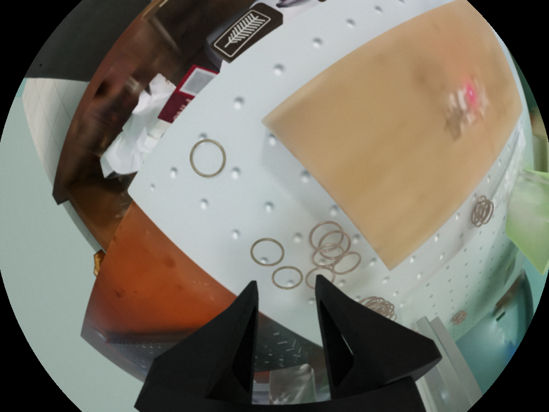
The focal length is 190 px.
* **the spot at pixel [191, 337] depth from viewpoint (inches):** 2
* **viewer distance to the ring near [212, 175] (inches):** 4
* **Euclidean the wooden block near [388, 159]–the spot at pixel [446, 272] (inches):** 6
